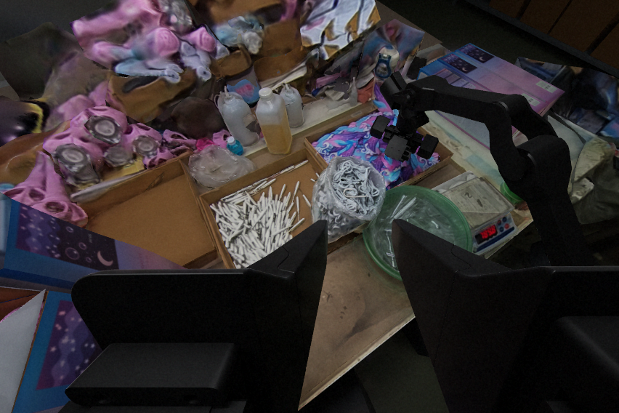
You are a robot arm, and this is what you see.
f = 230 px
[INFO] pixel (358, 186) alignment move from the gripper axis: 3.3 centimetres to the right, 11.6 centimetres down
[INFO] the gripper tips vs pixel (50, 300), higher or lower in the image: higher
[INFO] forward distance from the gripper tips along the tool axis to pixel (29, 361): 2.1 centimetres
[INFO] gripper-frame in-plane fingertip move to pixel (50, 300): 27.3 centimetres to the left, 10.6 centimetres down
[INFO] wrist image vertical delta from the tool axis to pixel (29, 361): 13.3 centimetres down
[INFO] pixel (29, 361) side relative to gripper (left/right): left
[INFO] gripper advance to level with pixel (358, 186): 42.9 centimetres
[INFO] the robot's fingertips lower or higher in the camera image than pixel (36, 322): higher
